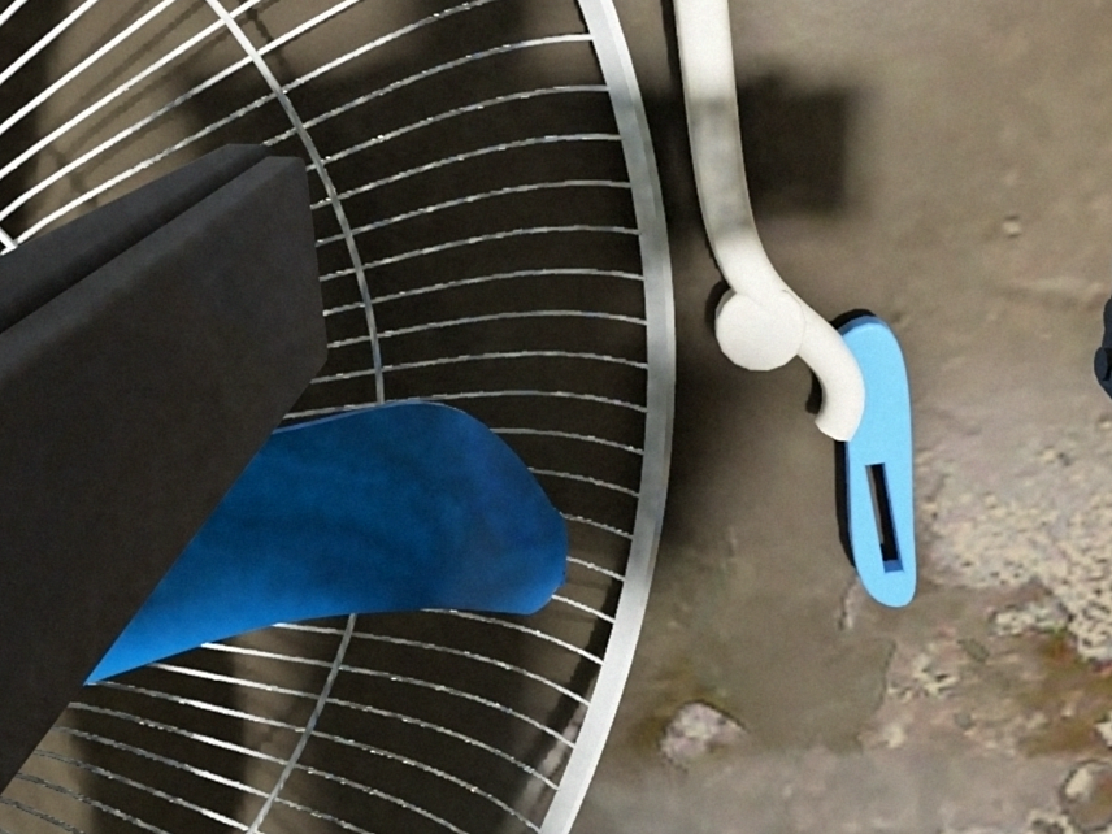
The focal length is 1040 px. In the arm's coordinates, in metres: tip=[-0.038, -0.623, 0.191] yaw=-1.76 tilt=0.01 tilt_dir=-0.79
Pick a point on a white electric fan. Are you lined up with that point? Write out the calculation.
White electric fan: at (450, 496)
Spot straight below the gripper: (692, 57)
Gap right in the picture ≈ -0.049 m
Gap up in the picture ≈ -0.086 m
Picture right, in the arm's axes = (cos(yaw), sin(yaw)) = (cos(-1.76), sin(-1.76)) = (-0.188, -0.982)
Picture up, in the arm's axes = (-sin(yaw), cos(yaw)) = (0.982, -0.188)
Move = gap right · picture right + gap up · picture up = -0.049 · (-0.188, -0.982) + (-0.086) · (0.982, -0.188) = (-0.075, 0.064) m
Goal = tip + move = (-0.038, -0.623) + (-0.075, 0.064) = (-0.113, -0.559) m
Distance to move = √((-0.075)² + 0.064²) = 0.099 m
Lined up (within 0.02 m)? 0.099 ≥ 0.02, so no
